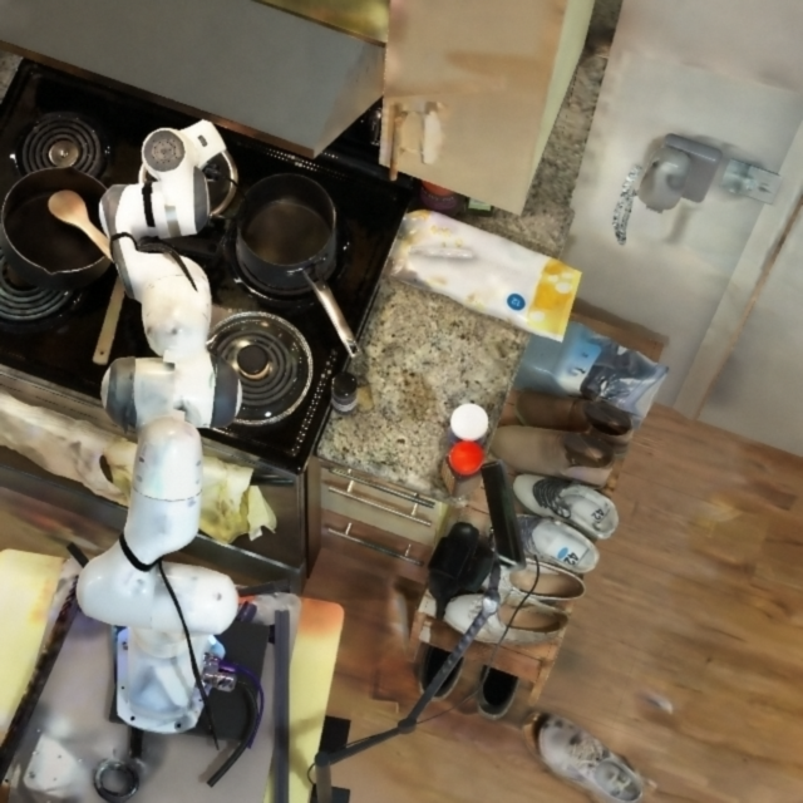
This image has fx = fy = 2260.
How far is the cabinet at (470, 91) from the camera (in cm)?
340.4
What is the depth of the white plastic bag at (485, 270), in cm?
414.8
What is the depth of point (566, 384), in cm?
434.2
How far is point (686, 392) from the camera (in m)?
4.830
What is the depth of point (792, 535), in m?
4.873
